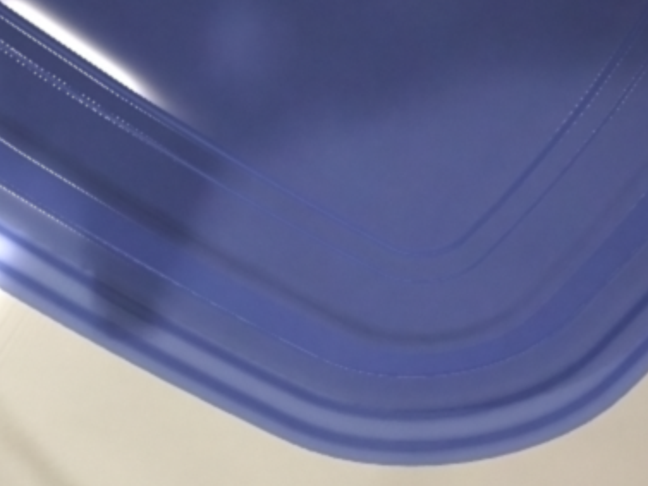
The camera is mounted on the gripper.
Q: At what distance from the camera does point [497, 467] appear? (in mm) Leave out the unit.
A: 211
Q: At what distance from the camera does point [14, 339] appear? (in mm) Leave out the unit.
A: 202
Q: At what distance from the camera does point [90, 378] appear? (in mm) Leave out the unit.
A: 204
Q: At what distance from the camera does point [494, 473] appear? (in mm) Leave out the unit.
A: 211
